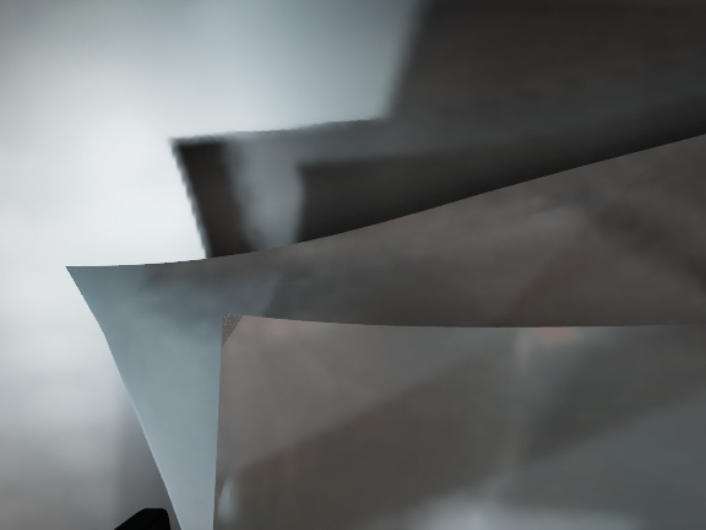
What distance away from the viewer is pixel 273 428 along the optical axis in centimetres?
9.9

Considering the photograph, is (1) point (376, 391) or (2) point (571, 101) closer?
(1) point (376, 391)

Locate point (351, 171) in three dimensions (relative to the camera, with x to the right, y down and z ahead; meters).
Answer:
(0.000, -0.014, 0.148)

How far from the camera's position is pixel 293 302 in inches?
5.03

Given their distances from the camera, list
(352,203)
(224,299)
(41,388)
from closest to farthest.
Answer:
(224,299) → (352,203) → (41,388)

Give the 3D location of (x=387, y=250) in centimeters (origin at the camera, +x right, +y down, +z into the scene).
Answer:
(0.5, -0.2, 12.6)

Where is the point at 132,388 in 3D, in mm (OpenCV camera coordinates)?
(-31, 18, 140)

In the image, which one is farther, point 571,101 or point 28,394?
point 28,394

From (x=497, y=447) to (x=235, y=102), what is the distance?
7.4 cm

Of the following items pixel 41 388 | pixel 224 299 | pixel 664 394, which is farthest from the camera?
pixel 41 388

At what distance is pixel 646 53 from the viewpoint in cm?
13.2

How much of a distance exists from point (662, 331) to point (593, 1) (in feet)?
0.193

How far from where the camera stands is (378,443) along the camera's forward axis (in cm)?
9.6

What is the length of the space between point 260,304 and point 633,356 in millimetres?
55

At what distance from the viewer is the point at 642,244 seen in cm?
11.9

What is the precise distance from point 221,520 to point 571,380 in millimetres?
45

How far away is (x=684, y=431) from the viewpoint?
9.0 cm

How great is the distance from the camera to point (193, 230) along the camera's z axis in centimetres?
15.7

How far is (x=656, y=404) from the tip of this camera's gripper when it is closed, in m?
0.037

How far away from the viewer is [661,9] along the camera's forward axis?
0.129 meters

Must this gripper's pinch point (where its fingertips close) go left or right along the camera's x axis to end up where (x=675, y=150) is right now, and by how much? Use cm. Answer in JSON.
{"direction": "right", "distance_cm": 2.9}

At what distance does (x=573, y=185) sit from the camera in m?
0.122

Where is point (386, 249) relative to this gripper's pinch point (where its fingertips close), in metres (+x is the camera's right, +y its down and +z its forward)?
(-0.007, -0.036, 0.011)

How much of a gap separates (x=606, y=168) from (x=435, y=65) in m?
0.030

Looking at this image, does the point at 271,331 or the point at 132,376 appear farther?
the point at 132,376

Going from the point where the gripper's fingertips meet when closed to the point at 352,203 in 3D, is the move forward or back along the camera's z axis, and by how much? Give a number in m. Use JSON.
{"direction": "forward", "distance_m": 0.035}
